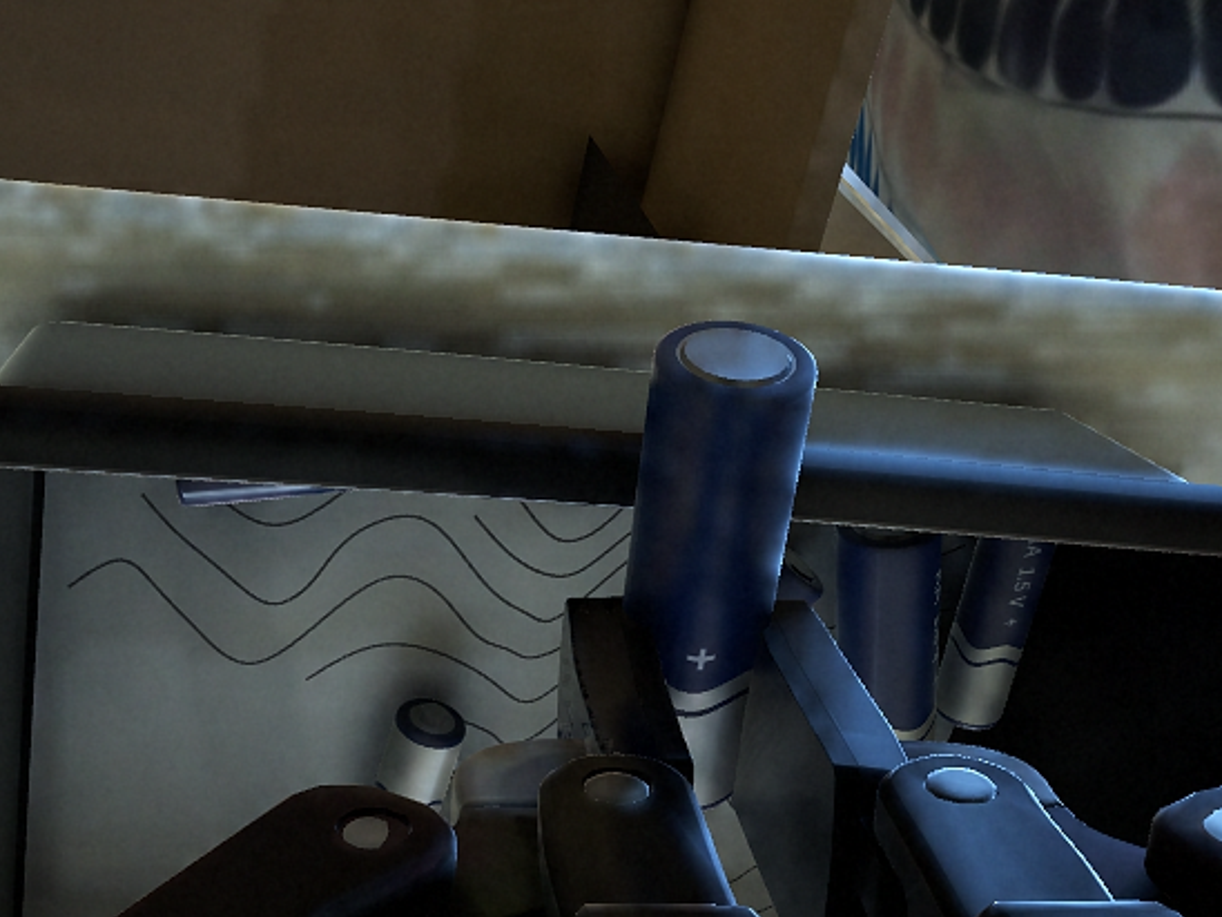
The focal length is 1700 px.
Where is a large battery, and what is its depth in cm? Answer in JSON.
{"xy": [712, 393], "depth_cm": 14.1}
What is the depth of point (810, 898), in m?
0.141
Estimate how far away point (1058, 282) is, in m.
0.245
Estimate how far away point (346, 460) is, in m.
0.170
